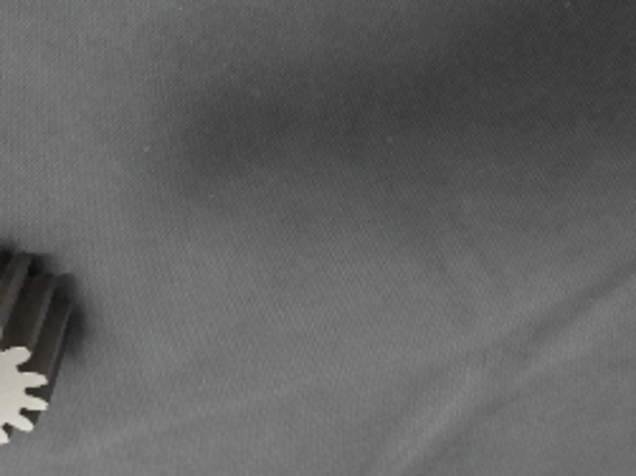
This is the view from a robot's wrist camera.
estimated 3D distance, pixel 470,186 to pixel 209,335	72 mm.
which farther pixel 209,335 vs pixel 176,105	Pixel 209,335.
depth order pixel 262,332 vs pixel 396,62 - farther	Pixel 262,332.
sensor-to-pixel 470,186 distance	175 mm.
